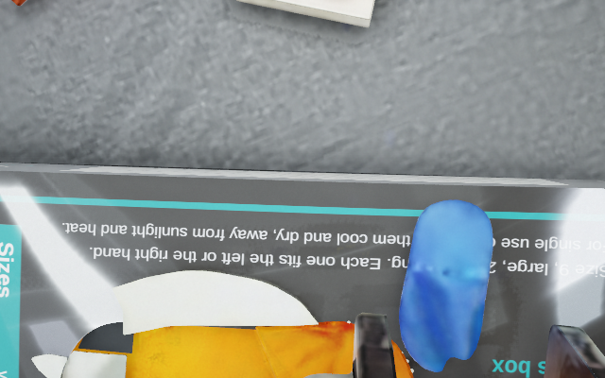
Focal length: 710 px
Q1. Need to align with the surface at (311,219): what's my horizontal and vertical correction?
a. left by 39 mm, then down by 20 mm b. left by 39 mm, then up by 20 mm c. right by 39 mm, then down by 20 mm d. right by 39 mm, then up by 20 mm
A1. b.

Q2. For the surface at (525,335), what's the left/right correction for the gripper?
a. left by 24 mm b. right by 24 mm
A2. b.

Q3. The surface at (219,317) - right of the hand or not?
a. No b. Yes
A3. a.

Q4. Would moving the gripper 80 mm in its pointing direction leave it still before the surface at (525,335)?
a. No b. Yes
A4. a.

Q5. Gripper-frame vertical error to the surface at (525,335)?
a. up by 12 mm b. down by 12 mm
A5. b.

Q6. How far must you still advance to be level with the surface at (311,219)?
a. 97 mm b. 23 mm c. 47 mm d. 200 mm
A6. c.

